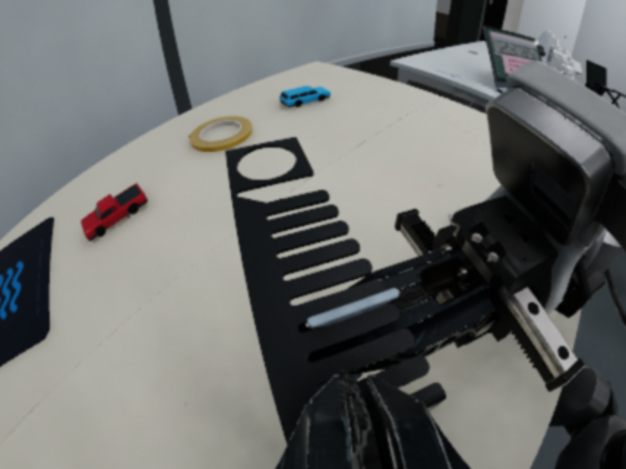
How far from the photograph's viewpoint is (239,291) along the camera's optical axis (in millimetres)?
306

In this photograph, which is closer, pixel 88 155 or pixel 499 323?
pixel 499 323

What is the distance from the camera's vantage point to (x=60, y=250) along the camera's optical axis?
355 millimetres

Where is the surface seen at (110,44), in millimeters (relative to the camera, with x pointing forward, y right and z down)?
(482, -443, -418)

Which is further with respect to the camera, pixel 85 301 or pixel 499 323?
pixel 85 301

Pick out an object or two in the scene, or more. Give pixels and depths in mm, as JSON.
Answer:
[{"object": "red toy car", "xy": [111, 206], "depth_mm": 363}, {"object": "blue toy car", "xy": [303, 92], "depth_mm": 579}, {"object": "yellow tape roll", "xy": [218, 145], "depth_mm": 483}]

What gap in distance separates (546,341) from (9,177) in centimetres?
82.0

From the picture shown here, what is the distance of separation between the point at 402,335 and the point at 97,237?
0.439 metres

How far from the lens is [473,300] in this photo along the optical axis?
0.102 metres

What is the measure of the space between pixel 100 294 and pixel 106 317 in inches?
1.48

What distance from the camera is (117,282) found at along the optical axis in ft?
1.035

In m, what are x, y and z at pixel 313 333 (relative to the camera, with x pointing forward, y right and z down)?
(0.090, 0.000, 0.030)

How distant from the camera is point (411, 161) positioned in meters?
0.455

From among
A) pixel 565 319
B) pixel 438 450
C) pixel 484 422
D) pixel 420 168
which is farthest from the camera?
pixel 420 168

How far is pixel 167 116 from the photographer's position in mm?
703

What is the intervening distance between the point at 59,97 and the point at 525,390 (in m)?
0.889

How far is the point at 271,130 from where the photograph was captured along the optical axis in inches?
20.83

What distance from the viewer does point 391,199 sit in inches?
15.53
